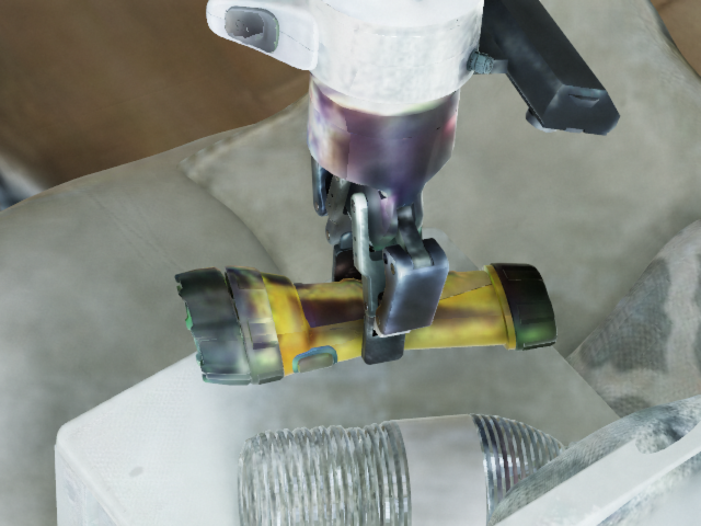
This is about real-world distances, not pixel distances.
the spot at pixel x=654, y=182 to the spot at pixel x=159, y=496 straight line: 0.47 m.
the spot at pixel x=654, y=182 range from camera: 1.50 m.
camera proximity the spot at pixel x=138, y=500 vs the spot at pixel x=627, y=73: The spot at pixel x=138, y=500.
